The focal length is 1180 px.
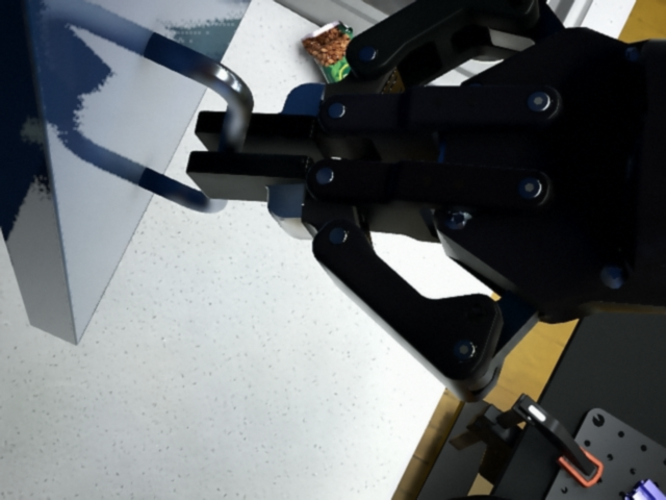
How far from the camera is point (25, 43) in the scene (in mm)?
200

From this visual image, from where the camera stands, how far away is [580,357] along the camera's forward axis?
1155 millimetres

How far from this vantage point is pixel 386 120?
1.077 ft

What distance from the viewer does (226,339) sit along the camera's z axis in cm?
102.3

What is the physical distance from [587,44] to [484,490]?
5.433 feet

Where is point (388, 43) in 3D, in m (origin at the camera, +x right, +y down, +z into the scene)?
(0.016, -0.059, 0.337)

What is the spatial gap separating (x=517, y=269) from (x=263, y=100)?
80.6cm

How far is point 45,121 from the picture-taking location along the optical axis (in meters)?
0.232

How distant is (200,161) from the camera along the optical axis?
13.47 inches

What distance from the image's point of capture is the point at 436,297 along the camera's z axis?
106.7 cm

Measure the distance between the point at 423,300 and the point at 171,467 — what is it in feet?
2.346

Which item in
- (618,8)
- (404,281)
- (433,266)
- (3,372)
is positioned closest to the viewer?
(404,281)

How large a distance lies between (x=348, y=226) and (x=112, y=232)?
105 millimetres

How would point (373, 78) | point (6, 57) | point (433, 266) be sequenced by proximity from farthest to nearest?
1. point (433, 266)
2. point (373, 78)
3. point (6, 57)

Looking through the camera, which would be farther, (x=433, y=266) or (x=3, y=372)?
(x=433, y=266)

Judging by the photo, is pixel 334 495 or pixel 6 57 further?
pixel 334 495

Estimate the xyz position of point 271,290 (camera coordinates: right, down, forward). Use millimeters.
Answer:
(-55, 35, 1042)

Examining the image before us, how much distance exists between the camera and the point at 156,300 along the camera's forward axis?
3.352ft

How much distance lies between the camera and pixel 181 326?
3.343ft

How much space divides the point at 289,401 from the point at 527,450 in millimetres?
251

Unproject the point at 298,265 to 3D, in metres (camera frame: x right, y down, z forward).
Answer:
(-0.031, 0.013, 1.053)

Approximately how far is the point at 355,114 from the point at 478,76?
36 mm

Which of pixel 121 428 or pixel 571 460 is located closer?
pixel 121 428
